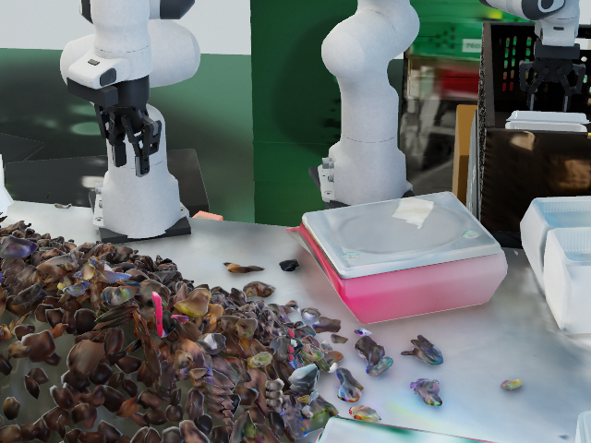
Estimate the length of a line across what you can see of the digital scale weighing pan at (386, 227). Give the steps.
Actual size ≈ 29.4 cm
Opposite edges: (319, 246), (479, 222)
Size in the image = sqrt((479 - 319)^2 + (246 - 222)^2) = 162 px
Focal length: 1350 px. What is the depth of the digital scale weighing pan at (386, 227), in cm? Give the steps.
Distance = focal length * actual size / size in the image = 1350 * 29.4 / 162 = 245.0 cm
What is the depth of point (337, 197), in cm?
266.9
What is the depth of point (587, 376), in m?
2.157
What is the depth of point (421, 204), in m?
2.444
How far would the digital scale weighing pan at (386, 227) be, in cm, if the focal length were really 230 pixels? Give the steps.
Distance = focal length * actual size / size in the image = 230 * 29.4 / 162 = 41.7 cm
